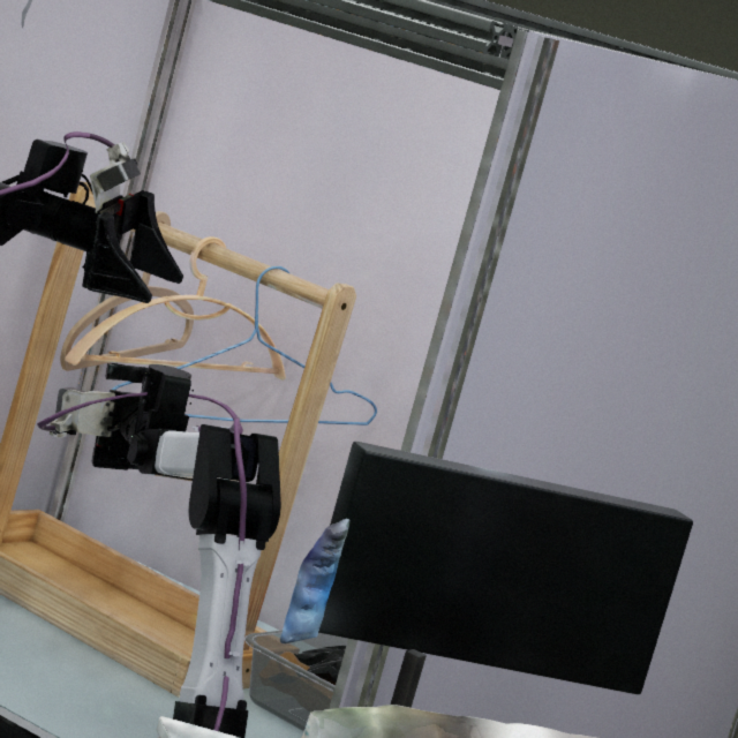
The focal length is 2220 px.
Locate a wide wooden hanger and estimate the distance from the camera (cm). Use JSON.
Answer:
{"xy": [83, 348], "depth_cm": 306.0}

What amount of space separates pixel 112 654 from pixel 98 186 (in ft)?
2.264

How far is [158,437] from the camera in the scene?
276.6cm

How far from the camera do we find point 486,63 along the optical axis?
2040 mm

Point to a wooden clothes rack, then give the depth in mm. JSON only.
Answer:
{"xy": [80, 592], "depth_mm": 3329}

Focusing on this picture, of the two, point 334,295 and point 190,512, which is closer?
point 190,512

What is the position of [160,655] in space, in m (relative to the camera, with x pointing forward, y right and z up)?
(3.035, -0.285, -0.392)

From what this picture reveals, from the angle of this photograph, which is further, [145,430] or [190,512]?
[145,430]

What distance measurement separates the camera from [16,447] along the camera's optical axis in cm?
339.5

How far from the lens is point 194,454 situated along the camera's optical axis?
2.665 meters

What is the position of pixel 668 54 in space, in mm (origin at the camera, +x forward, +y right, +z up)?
(3033, 409, 429)

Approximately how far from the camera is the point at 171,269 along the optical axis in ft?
9.488

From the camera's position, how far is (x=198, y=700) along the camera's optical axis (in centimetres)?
250.9

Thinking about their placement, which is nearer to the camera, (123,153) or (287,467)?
(123,153)

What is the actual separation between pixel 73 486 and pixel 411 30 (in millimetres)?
1793

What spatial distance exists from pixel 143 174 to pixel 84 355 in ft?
1.754

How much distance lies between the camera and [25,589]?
3199 millimetres

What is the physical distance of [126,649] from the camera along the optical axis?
307.5 cm

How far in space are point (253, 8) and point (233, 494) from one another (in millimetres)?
623
